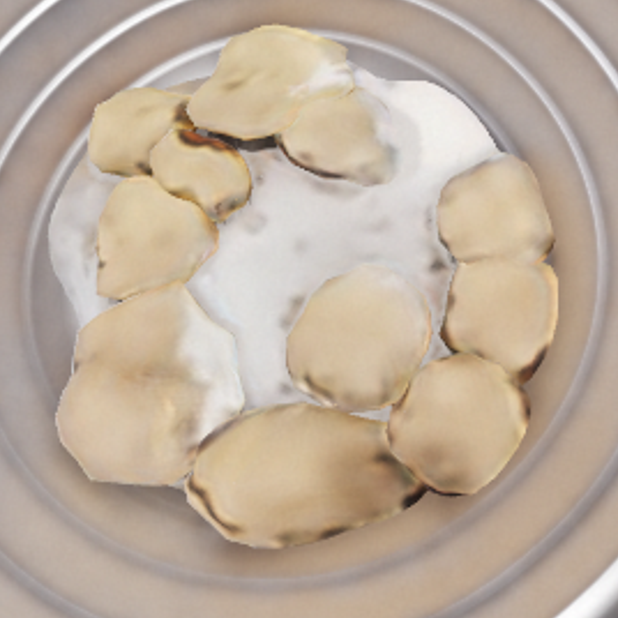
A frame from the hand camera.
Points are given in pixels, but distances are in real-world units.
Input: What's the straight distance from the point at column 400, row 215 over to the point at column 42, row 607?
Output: They're about 215 millimetres apart.
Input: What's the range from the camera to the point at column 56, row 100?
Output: It's 256 millimetres away.
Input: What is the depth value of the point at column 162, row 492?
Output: The camera is 225 millimetres from the point at column 162, row 492.
